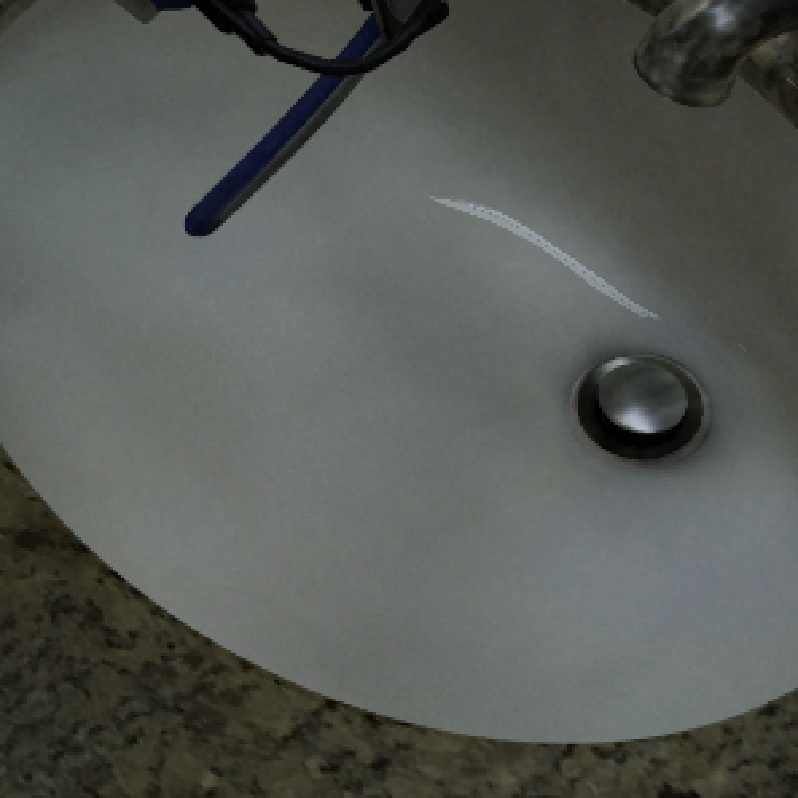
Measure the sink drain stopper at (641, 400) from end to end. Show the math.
Physical span ≈ 3.5 cm
Edge pixels: (610, 432), (668, 373)
Span in the image = √((668 - 610)² + (432 - 373)²) = 83 px
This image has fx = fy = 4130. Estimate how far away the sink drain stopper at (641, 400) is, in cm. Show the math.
Depth = focal length × physical span / span in the image = 4130 × 3.5 / 83 = 174.2 cm
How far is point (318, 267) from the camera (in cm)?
168.2
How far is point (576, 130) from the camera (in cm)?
170.2
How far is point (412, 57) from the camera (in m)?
1.702
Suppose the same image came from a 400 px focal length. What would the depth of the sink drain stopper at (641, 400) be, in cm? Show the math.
Depth = focal length × physical span / span in the image = 400 × 3.5 / 83 = 16.9 cm
